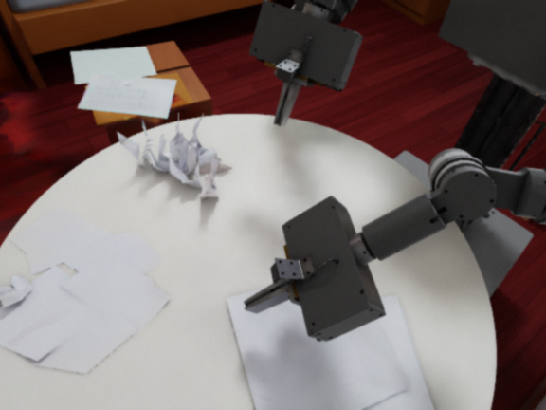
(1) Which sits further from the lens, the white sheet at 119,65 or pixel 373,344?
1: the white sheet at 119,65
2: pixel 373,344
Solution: 1
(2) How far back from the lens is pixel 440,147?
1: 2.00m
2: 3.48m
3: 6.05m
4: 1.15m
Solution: 1
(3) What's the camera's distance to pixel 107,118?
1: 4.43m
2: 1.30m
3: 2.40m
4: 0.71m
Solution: 2
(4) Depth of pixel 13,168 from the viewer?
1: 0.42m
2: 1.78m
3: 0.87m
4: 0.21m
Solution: 2
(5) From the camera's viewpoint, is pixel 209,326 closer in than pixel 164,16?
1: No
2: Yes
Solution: 2
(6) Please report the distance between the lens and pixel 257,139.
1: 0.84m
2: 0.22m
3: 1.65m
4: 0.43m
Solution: 1
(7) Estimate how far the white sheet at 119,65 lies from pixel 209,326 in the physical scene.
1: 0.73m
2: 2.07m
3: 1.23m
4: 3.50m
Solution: 3
